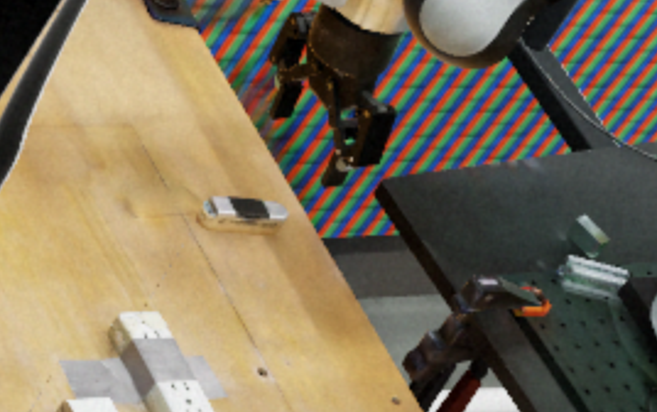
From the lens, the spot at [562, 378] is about 8.6 ft away.
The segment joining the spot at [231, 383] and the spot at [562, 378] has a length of 1.0 ft.
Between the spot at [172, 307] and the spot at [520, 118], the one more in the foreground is the spot at [172, 307].
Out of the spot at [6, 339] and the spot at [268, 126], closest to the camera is the spot at [6, 339].
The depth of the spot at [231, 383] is 8.3 ft.
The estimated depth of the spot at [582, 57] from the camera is 12.2 ft.
